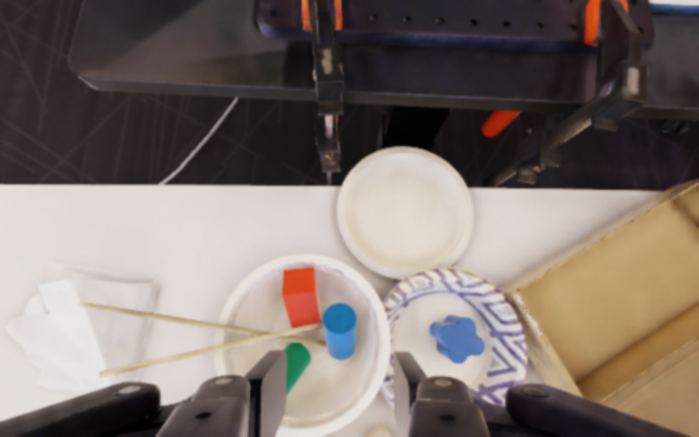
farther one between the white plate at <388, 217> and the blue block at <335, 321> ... white plate
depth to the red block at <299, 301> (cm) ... 30
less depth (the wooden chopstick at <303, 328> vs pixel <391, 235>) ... wooden chopstick at <303, 328>
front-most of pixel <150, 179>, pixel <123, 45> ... pixel <123, 45>
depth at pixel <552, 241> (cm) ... 38
